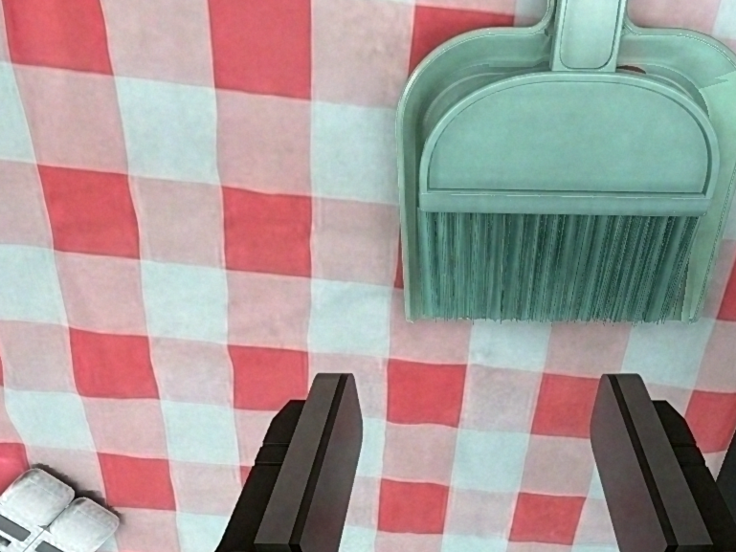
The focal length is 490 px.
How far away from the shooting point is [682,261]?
0.631 feet

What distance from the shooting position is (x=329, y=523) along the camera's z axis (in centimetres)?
8.6

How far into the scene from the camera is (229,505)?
1.012 feet

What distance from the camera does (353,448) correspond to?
103 mm

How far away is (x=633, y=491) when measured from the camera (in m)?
0.073

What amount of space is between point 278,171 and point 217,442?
159 millimetres

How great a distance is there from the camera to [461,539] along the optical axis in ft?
0.944

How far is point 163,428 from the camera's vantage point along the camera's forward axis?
296 mm

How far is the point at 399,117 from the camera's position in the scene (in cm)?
18.8

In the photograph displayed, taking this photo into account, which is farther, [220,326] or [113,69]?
[220,326]

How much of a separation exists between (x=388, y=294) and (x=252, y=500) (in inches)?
6.46

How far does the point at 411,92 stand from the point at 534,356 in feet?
0.460

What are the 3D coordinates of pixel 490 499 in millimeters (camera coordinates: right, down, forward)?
(73, 133, 270)

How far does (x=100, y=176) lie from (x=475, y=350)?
0.191 m

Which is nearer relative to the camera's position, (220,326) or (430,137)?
(430,137)

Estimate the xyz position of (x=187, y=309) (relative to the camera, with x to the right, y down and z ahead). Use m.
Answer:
(-0.086, 0.018, 0.266)

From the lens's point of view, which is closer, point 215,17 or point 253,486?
point 253,486
